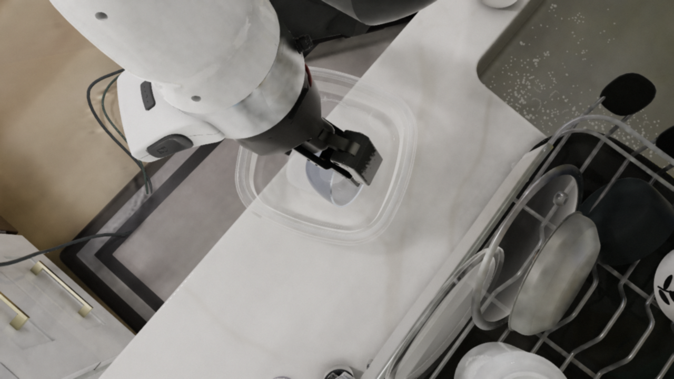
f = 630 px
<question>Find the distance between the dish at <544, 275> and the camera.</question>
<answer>Roughly 508 millimetres</answer>
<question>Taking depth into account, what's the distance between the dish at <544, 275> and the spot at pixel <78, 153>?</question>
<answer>Roughly 1364 millimetres</answer>
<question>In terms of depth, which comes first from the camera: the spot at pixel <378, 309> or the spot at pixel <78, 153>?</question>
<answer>The spot at pixel <378, 309></answer>
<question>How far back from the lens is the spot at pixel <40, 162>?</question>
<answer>Roughly 1585 millimetres</answer>
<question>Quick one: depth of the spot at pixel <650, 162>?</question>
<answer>Roughly 656 millimetres</answer>
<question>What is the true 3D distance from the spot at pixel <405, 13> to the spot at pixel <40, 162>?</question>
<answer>Roughly 1485 millimetres</answer>
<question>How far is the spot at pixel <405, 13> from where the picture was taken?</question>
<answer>Roughly 319 millimetres</answer>
